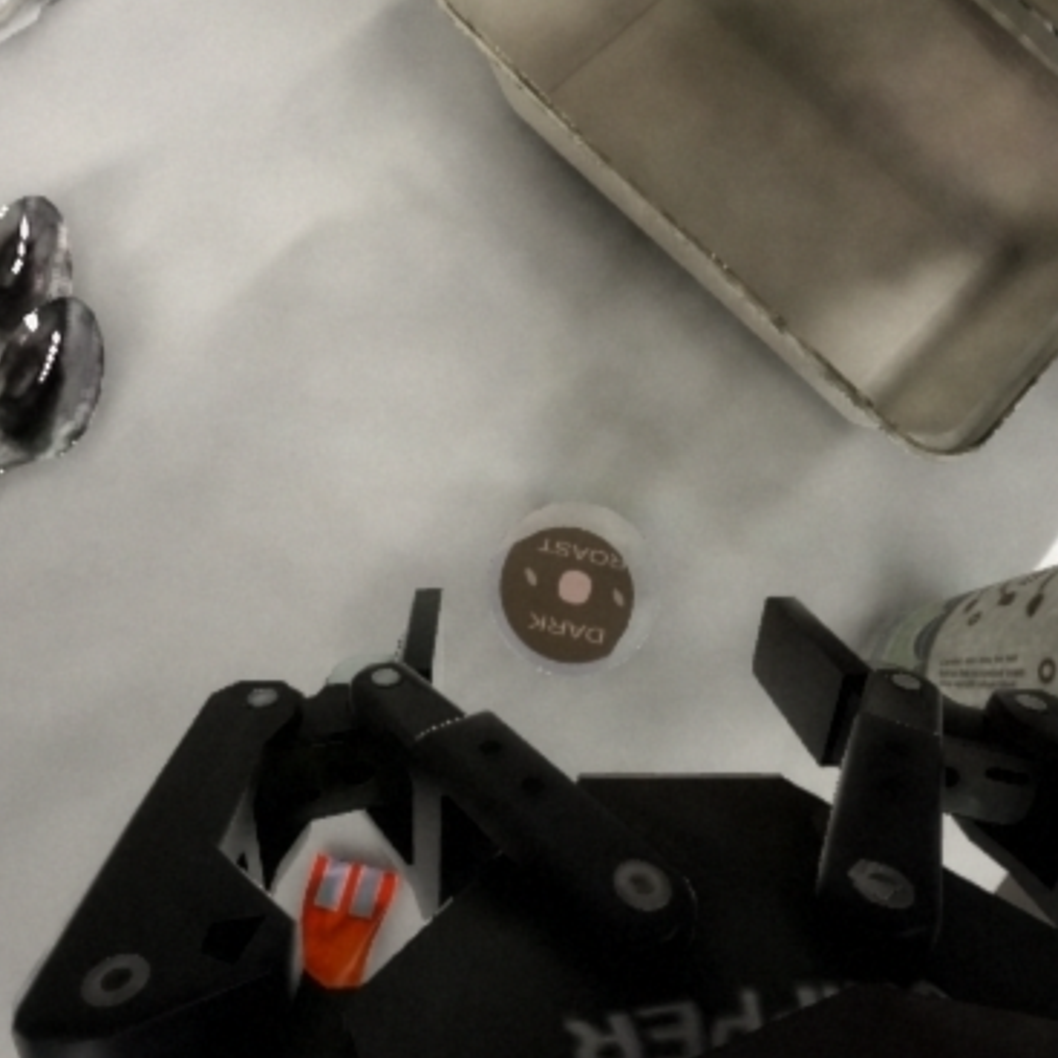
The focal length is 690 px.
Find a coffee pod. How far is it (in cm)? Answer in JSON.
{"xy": [598, 615], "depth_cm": 19.9}
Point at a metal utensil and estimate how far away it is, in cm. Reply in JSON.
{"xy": [67, 364], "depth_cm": 23.4}
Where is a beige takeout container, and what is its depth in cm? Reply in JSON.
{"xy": [851, 203], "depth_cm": 27.5}
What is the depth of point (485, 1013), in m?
0.065
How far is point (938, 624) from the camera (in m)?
0.207
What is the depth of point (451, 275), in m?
0.259
